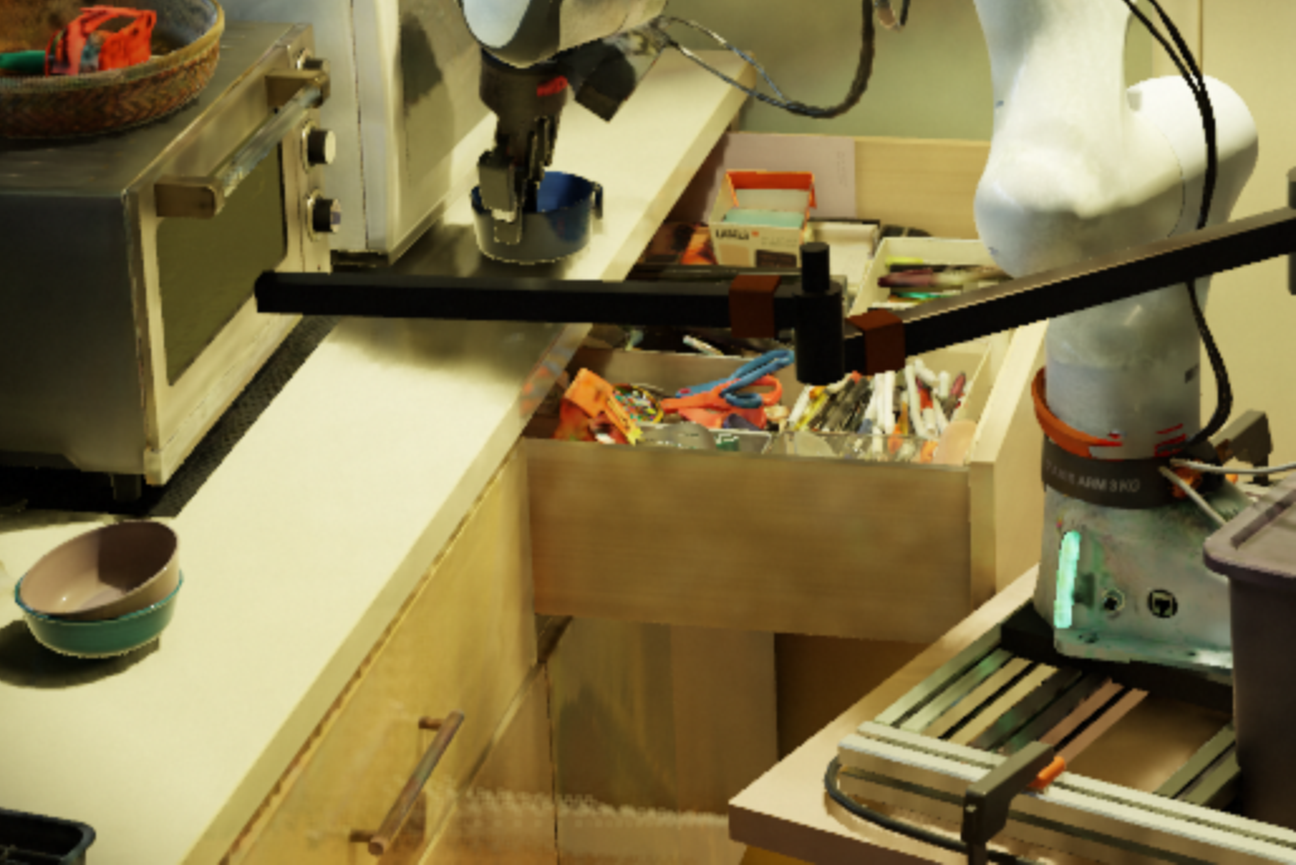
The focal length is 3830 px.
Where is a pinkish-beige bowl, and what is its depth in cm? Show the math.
Pixel: (137, 568)
Edges: (17, 594), (178, 554)
Size in pixels = sqrt((178 - 17)**2 + (594 - 554)**2) = 166 px
Real size ~ 11.7 cm
Depth = focal length * real size / size in pixels = 3830 * 11.7 / 166 = 269.9 cm
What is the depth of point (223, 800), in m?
2.430
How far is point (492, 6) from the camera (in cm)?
298.5
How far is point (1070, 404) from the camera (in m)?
2.731
